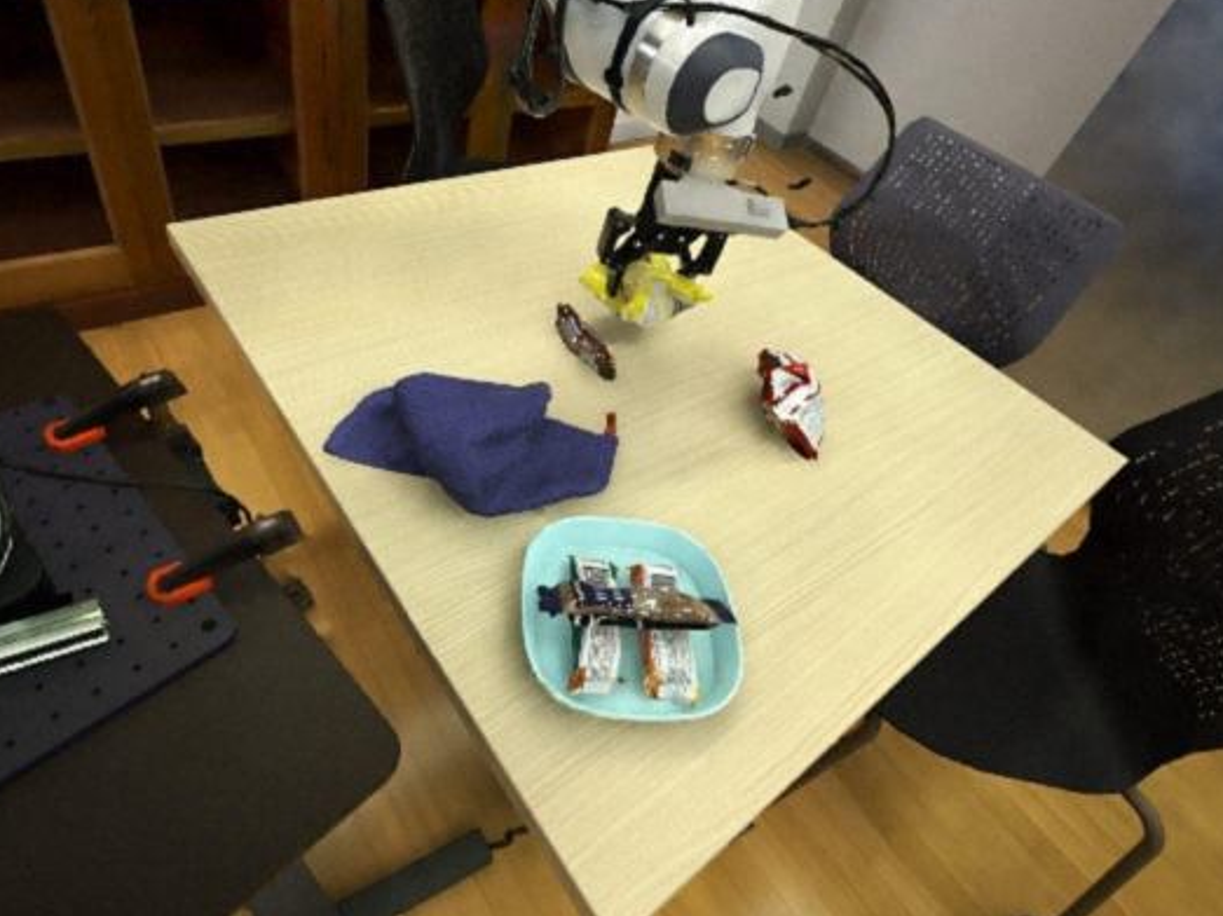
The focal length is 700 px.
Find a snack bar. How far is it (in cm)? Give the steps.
Location: (636, 607)
Edge pixels: (536, 602), (728, 609)
Size in pixels = √((728 - 536)² + (609 - 602)²) = 192 px
Physical size ≈ 16.4 cm
Depth = focal length · physical size / size in pixels = 700 · 16.4 / 192 = 59.8 cm
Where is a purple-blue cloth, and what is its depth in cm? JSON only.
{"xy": [511, 460], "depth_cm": 62.2}
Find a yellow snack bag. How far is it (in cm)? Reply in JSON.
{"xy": [650, 305], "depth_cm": 79.5}
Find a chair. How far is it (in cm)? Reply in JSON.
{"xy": [429, 155], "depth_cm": 154.0}
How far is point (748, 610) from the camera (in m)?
0.641
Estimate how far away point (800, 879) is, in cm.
114.2
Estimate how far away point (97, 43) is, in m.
1.289
